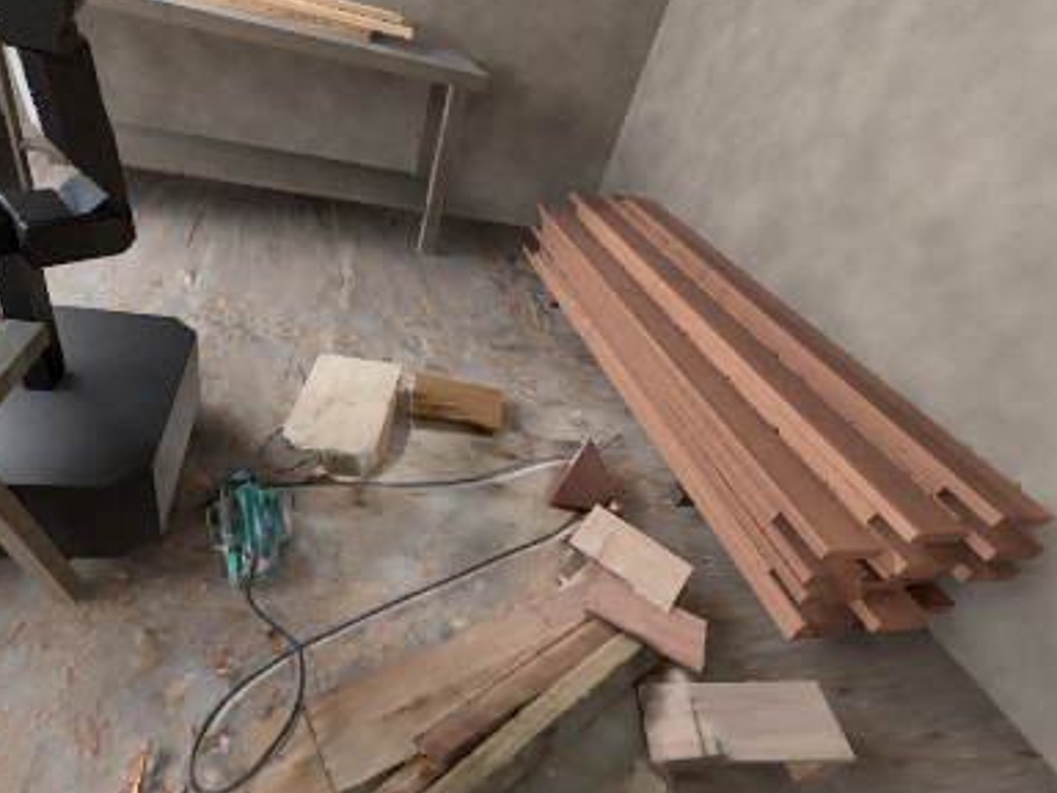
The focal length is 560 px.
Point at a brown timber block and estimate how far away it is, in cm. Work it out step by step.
Location: (436, 403)
Edge pixels: (410, 399), (500, 412)
Apparent size = √((500 - 410)² + (412 - 399)²) = 91 px
Actual size ≈ 29.0 cm
Depth = focal length × actual size / apparent size = 560 × 29.0 / 91 = 178.5 cm
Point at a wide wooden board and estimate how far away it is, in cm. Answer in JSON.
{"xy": [425, 686], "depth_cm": 104.8}
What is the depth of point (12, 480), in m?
0.987
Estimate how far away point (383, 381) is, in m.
1.587
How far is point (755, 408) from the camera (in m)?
1.668
